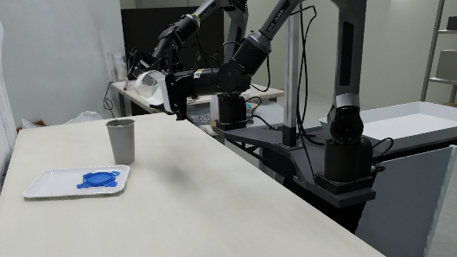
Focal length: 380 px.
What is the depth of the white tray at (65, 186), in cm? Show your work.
Physical size ≈ 25.8 cm
Opposite edges: (31, 183), (126, 178)
Apparent size = sqrt((126 - 31)^2 + (183 - 178)^2) = 95 px
Depth = focal length * physical size / apparent size = 380 * 25.8 / 95 = 103.2 cm
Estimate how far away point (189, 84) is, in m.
0.82
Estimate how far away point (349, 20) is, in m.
0.68
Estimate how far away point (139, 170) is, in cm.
109.9
